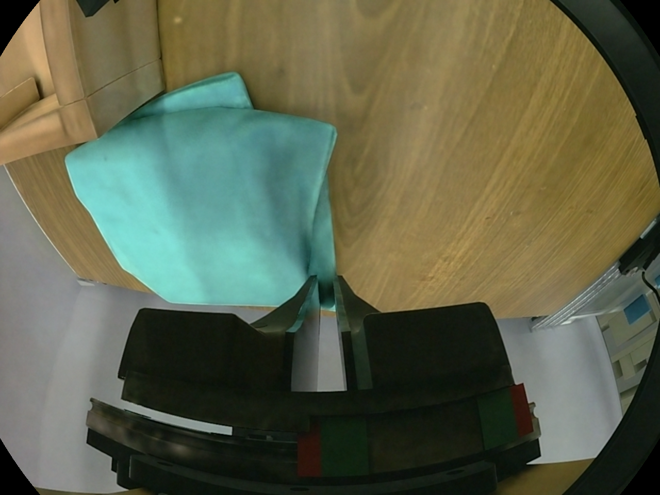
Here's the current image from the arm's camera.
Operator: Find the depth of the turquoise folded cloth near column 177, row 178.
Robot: 125 mm
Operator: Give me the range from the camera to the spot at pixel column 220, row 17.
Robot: 72 mm
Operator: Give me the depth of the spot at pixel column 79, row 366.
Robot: 205 mm
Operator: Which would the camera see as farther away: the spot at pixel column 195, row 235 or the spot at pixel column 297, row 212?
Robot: the spot at pixel column 195, row 235
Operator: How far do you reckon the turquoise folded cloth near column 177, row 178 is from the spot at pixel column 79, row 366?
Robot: 321 mm
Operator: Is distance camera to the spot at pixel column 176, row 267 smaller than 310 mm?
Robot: yes
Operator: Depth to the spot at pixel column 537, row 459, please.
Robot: 208 mm
